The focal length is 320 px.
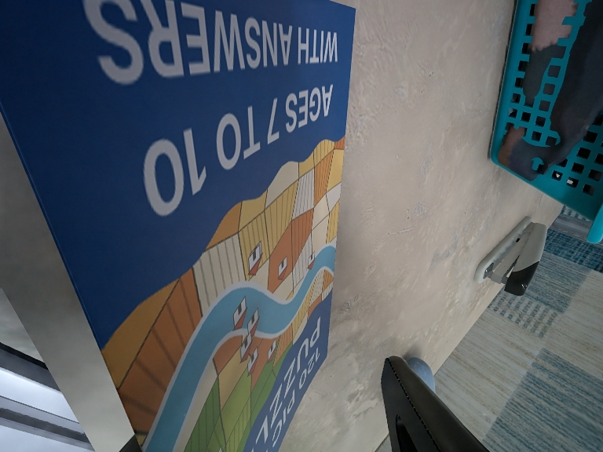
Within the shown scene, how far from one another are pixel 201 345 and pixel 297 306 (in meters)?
0.079

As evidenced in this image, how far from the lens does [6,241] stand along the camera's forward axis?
0.263ft

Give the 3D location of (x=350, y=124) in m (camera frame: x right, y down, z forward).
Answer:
(0.027, -0.057, 0.177)

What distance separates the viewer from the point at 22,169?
77 mm

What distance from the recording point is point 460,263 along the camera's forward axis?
0.393m

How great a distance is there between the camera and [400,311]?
33.0 centimetres

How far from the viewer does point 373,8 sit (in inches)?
6.11

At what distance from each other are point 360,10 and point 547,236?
2.598ft

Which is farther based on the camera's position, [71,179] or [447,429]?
[447,429]

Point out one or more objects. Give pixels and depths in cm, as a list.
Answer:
- turquoise plastic basket [587, 209]: 24.9 cm
- dark grey cloth [586, 60]: 20.5 cm

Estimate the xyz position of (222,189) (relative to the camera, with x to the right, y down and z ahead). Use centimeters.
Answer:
(-1.6, -0.7, 6.4)

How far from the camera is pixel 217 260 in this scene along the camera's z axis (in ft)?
0.217

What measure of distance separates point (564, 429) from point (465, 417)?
13.6 centimetres

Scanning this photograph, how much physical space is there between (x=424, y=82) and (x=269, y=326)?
0.597 feet

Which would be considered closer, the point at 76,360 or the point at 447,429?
the point at 447,429

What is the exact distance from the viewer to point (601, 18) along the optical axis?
19.1 cm

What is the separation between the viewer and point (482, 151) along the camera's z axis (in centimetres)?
30.3
